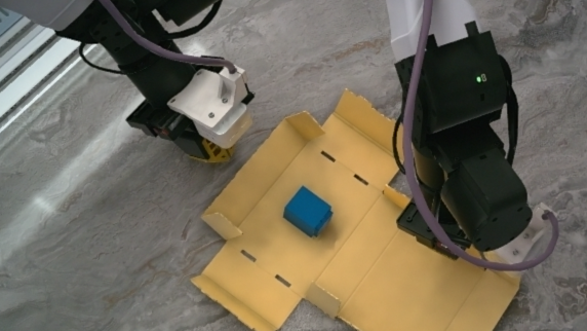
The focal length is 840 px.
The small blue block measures 46 mm across.
